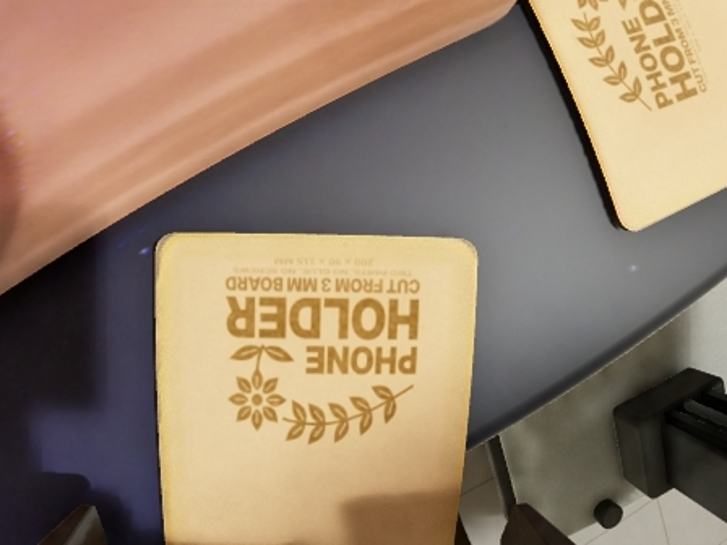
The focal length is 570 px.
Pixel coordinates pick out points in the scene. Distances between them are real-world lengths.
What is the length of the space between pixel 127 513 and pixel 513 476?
754 mm

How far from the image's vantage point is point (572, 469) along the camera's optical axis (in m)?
0.749

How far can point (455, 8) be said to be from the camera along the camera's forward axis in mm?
97

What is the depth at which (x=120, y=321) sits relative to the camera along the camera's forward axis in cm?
11.4

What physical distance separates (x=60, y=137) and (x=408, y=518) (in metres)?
0.105

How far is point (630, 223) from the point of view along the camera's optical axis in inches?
4.88

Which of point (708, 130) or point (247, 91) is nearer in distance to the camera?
point (247, 91)

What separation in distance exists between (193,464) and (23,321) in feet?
0.165

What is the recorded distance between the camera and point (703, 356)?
2.525ft

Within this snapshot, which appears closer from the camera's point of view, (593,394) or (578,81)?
(578,81)

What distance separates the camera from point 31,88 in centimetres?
4.9

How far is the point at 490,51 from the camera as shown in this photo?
0.121 meters

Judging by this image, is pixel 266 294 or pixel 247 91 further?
pixel 266 294

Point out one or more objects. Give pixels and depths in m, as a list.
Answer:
- large tan wooden panel (666,20): 0.123 m

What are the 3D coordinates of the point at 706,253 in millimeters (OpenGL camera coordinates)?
(91, 5, -131)

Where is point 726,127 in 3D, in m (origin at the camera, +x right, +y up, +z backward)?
(0.097, 0.038, -0.127)

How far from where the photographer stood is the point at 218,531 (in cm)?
11.5
